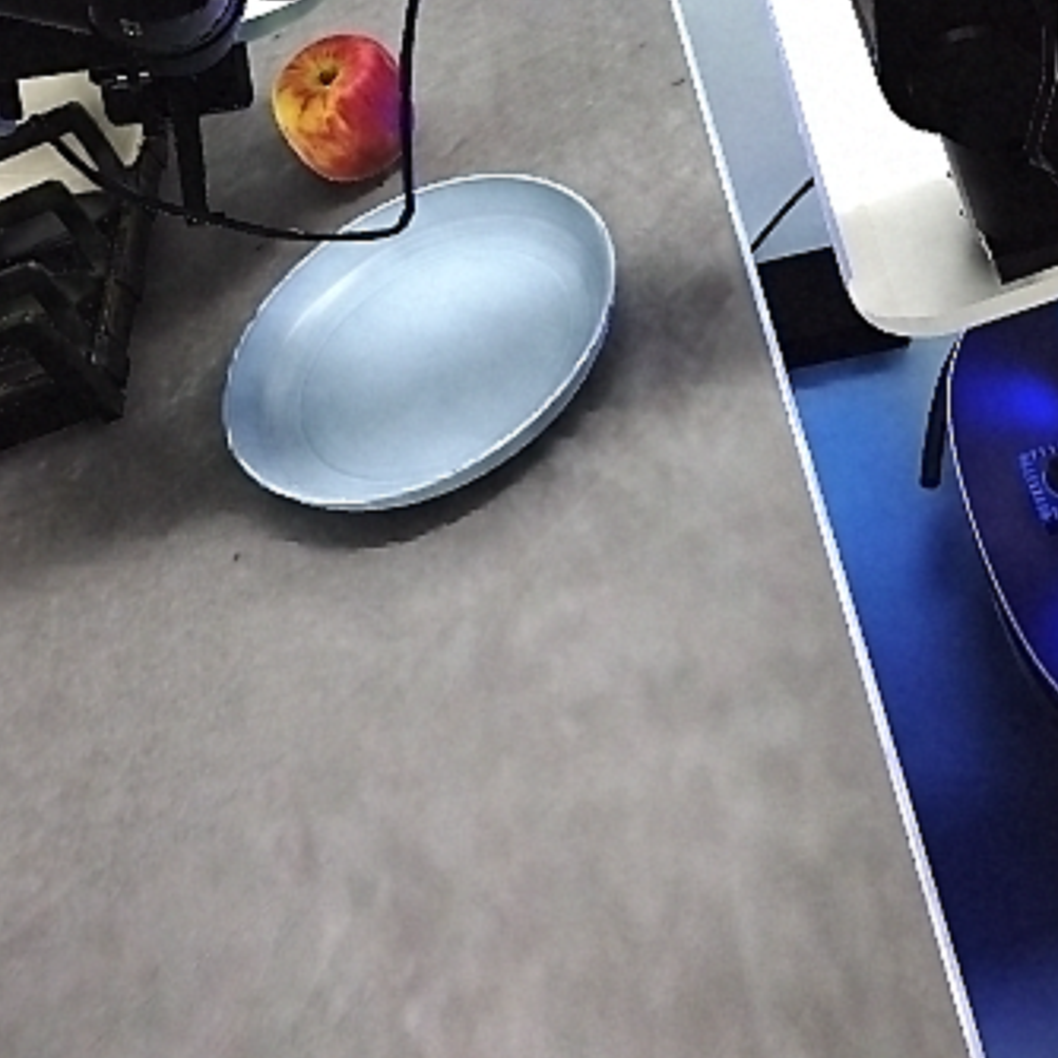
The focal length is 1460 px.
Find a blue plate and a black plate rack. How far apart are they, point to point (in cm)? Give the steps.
Blue plate: at (410, 397), depth ≈ 65.9 cm
Black plate rack: at (58, 350), depth ≈ 71.1 cm
Offset across the image ≈ 17.7 cm
Depth offset = 71.1 - 65.9 = 5.2 cm
Distance = √(offset across the image² + depth offset²) = √(17.7² + 5.2²) = 18.4 cm
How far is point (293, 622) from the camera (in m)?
0.606
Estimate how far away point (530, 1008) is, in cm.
45.7
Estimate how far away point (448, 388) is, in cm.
65.2
